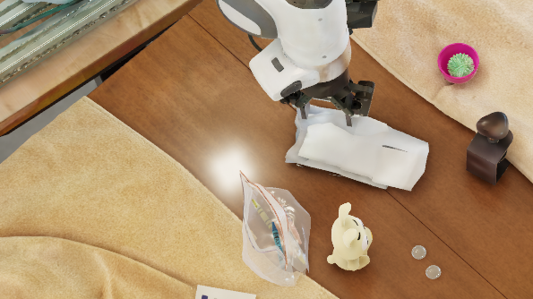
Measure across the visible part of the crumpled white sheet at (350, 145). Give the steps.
Physical span ≈ 19.1 cm
Opposite edges: (296, 131), (425, 166)
Span in the image = sqrt((425 - 296)^2 + (166 - 131)^2) = 134 px
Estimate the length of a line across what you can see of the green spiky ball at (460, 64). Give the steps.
Physical span ≈ 3.9 cm
Opposite edges: (448, 71), (472, 59)
Span in the image = sqrt((472 - 448)^2 + (71 - 59)^2) = 27 px
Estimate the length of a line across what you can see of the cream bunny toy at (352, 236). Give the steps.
Physical span ≈ 5.4 cm
Opposite edges: (331, 233), (371, 240)
Span in the image = sqrt((371 - 331)^2 + (240 - 233)^2) = 41 px
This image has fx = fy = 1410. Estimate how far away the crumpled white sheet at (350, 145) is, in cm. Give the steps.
Distance from the camera = focal length * physical span / span in the image = 1410 * 19.1 / 134 = 201.0 cm
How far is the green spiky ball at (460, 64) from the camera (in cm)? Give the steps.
Distance from the camera = focal length * physical span / span in the image = 1410 * 3.9 / 27 = 203.7 cm
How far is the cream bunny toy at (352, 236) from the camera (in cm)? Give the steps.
Distance from the camera = focal length * physical span / span in the image = 1410 * 5.4 / 41 = 185.7 cm
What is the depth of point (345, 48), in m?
1.796
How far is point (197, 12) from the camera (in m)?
2.141
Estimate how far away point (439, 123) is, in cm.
202.0
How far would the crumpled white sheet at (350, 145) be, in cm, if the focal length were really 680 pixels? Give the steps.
Distance from the camera = focal length * physical span / span in the image = 680 * 19.1 / 134 = 96.9 cm
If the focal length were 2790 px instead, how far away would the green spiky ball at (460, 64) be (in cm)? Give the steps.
Distance from the camera = focal length * physical span / span in the image = 2790 * 3.9 / 27 = 403.0 cm
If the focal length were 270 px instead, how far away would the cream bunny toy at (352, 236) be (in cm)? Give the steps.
Distance from the camera = focal length * physical span / span in the image = 270 * 5.4 / 41 = 35.6 cm
